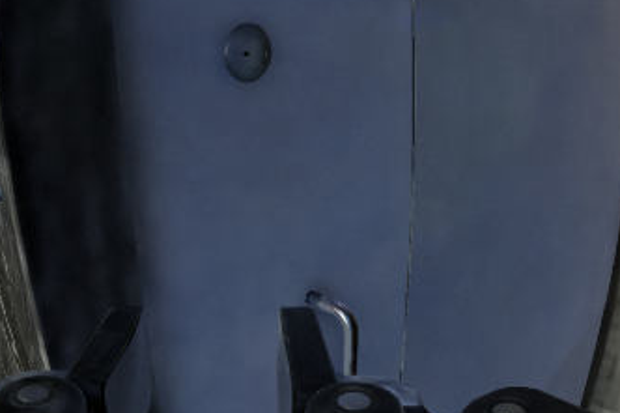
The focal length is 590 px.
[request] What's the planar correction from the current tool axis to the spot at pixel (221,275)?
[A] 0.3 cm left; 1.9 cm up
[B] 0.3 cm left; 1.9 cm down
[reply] B
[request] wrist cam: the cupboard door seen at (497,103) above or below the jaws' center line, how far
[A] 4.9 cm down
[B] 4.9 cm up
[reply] B
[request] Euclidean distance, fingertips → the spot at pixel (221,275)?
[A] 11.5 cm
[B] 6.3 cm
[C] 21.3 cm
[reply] A
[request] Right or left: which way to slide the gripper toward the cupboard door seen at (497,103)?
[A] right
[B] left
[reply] A
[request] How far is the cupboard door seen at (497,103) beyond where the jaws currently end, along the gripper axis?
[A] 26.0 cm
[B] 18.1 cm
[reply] A
